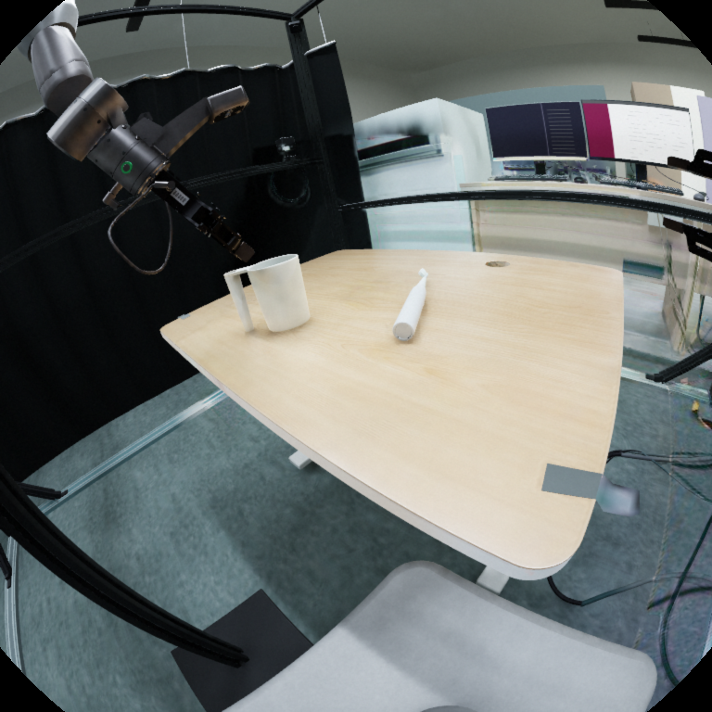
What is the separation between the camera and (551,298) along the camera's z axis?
0.375 m

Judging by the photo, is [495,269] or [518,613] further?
[495,269]

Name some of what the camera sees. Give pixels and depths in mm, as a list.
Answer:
- white electric toothbrush [408,323]: 334 mm
- white cup [269,285]: 401 mm

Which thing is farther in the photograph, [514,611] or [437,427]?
[514,611]

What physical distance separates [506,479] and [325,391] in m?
0.177

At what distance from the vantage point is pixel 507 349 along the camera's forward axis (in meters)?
0.292

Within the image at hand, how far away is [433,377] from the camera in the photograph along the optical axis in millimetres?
277

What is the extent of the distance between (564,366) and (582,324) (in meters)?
0.104

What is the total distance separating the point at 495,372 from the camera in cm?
26.4

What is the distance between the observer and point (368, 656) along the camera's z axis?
0.938 feet

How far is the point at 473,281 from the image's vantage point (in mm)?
483

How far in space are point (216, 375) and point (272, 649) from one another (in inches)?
24.64

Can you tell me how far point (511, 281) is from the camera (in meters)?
0.457

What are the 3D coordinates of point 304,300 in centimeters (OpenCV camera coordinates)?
(-7.3, -7.8, 44.1)

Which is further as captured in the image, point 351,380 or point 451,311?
point 451,311

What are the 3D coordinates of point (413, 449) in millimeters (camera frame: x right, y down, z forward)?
(40, 64, 209)

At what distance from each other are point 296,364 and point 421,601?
373mm

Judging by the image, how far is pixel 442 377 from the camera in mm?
274
